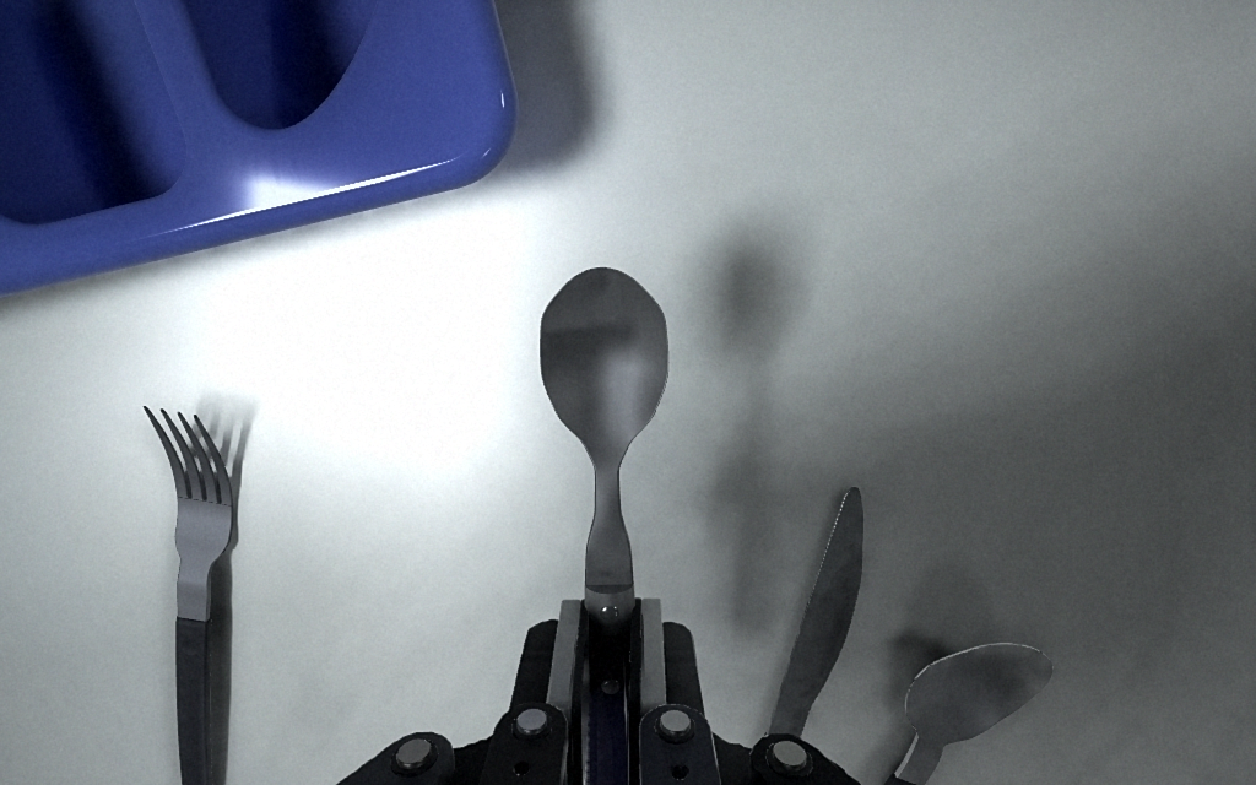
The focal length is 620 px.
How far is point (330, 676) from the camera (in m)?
0.241
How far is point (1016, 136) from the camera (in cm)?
18.9
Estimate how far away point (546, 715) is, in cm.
10.7
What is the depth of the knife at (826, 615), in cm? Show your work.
Physical size ≈ 1.8 cm
Opposite edges: (806, 609), (851, 624)
Size in the image = √((851 − 806)² + (624 − 609)²) = 47 px
Distance = focal length × physical size ÷ size in the image = 620 × 1.8 ÷ 47 = 23.7 cm
